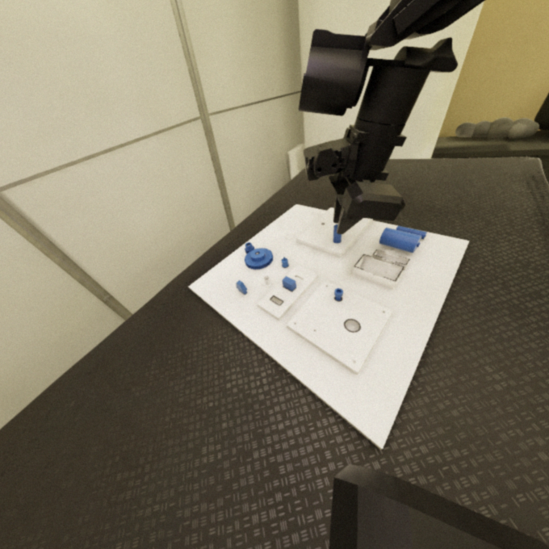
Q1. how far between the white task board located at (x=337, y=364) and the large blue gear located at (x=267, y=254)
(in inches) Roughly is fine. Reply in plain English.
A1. The estimated distance from the large blue gear located at (x=267, y=254) to the white task board located at (x=337, y=364) is 10 in.

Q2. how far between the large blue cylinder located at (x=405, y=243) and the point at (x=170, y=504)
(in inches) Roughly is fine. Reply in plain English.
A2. The estimated distance from the point at (x=170, y=504) to the large blue cylinder located at (x=405, y=243) is 19 in.

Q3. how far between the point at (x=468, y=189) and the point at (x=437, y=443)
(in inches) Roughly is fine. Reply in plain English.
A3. The estimated distance from the point at (x=437, y=443) to the point at (x=468, y=189) is 23 in.

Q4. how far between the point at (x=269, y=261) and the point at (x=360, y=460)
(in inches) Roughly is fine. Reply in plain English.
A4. The estimated distance from the point at (x=360, y=460) to the point at (x=269, y=261) is 12 in.

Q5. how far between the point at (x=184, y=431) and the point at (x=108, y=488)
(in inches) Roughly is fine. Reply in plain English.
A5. The estimated distance from the point at (x=108, y=488) to the point at (x=184, y=431) is 4 in.

